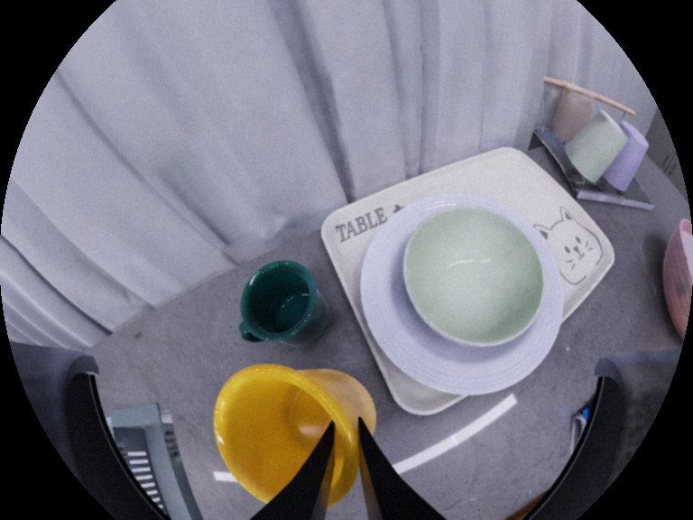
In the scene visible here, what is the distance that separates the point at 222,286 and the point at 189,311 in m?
0.074

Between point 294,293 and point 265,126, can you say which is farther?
point 294,293

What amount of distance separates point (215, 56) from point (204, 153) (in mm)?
113

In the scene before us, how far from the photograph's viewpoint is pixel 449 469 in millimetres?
155

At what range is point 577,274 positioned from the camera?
0.209 metres

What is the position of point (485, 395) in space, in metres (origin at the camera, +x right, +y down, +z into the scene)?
(0.139, 0.137, 0.185)

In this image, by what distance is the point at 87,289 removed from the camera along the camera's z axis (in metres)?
0.237

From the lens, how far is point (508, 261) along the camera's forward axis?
21.5cm

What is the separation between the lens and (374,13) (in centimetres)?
14.3

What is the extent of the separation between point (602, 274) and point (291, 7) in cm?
47.7

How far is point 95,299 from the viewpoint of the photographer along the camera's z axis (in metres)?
0.259

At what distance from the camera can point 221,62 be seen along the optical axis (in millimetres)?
144

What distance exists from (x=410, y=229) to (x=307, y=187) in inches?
5.66

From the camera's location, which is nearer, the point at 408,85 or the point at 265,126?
the point at 265,126

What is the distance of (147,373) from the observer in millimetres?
268

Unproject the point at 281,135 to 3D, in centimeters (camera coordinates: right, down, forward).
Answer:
(-7.0, -13.5, 23.0)

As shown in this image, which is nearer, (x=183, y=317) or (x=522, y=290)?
(x=522, y=290)

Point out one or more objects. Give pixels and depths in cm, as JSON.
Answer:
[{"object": "green bowl", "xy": [459, 256], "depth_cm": 24.8}, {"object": "dark green mug", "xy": [277, 310], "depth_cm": 27.3}, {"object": "light green cup", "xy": [586, 152], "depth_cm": 21.2}]
